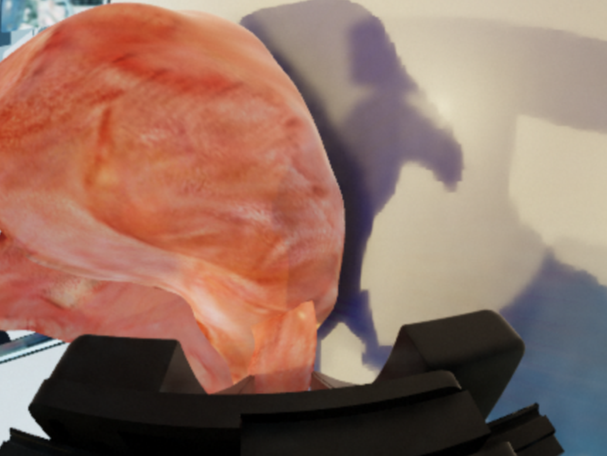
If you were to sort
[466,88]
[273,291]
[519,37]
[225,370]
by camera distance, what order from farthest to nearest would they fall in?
1. [225,370]
2. [273,291]
3. [466,88]
4. [519,37]

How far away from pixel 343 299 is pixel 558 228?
0.366ft

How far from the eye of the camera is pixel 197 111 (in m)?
0.096

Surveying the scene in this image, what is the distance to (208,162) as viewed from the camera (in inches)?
3.83

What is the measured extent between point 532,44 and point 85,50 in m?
0.142

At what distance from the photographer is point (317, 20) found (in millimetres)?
131

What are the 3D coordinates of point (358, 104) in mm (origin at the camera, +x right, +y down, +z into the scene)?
(24, -52, 131)

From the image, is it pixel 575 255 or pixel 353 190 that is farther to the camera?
pixel 353 190

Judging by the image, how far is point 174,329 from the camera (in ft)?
0.794

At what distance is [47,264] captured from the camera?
9.7 centimetres

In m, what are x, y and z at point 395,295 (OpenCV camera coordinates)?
(0.042, 0.030, 0.143)

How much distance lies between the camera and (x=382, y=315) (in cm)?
15.2

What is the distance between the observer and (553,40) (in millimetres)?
67

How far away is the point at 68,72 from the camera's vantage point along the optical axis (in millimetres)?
75

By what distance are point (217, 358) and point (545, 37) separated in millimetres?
279

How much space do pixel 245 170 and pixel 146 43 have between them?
5.9 cm

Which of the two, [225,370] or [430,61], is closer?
[430,61]

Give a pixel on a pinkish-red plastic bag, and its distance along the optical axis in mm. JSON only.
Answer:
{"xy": [227, 181], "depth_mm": 103}
